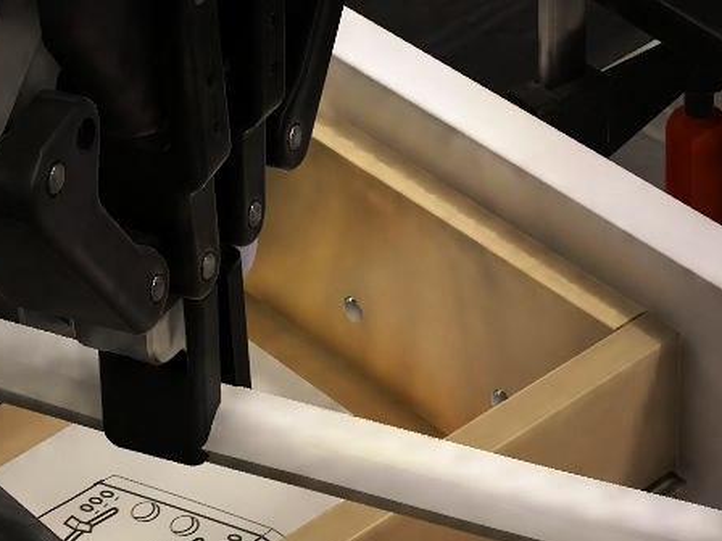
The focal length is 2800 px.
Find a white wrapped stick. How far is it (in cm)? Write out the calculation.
Position in the image: (518, 506)
Endpoints: (470, 534), (491, 452)
Span in pixels = √((491 − 470)² + (534 − 452)²) = 85 px
Actual span ≈ 1.5 cm
Depth = focal length × actual span ÷ span in pixels = 2800 × 1.5 ÷ 85 = 49.4 cm
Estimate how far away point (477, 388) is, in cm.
78.3
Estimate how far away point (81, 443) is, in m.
0.82
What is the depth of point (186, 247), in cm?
47.5
